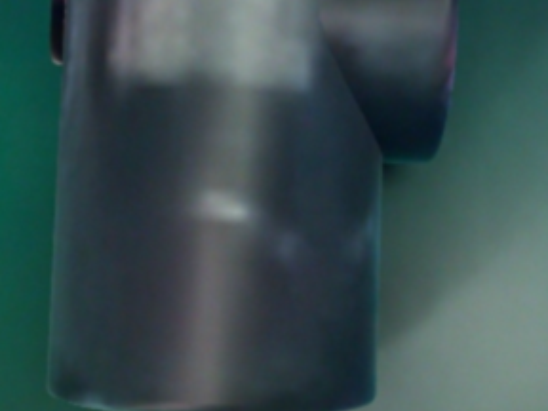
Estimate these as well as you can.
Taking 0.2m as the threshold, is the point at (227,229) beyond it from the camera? nope
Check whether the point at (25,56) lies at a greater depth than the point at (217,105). yep
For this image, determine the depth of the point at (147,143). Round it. ~0.12m
